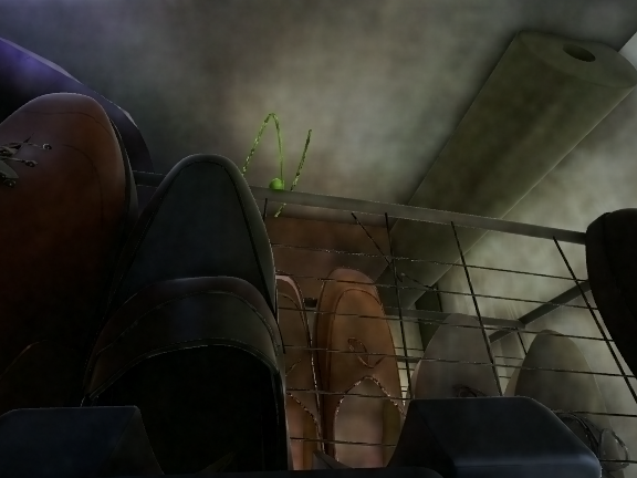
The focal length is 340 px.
Measure the straight-line distance from the shoe rack at (563,234) to the surface at (195,287).
A. 0.090 m B. 0.044 m C. 0.182 m D. 0.368 m
D
how far away is the surface at (195,287) from the camera in this shot
A. 0.216 m B. 0.145 m
B
Depth-wise, the surface at (284,451) or the shoe rack at (563,234): which comes first?
A. the shoe rack at (563,234) B. the surface at (284,451)
B
What's the straight distance from the rolled mat at (514,153) over to the surface at (284,451)?
A. 0.480 m B. 0.942 m C. 1.848 m
A
What's the camera's distance to the surface at (356,74)?
A. 0.210 m B. 0.732 m C. 0.318 m D. 0.483 m
D
How far does the rolled mat at (514,153) lie from the point of view of this shot?
A. 0.479 m B. 4.121 m C. 0.981 m D. 2.011 m
A
Distance of the surface at (334,342) from the lens?
A. 0.813 m B. 0.398 m
B
From where this photo was taken, how far away is the surface at (213,221)?
A. 0.099 m B. 0.218 m
B
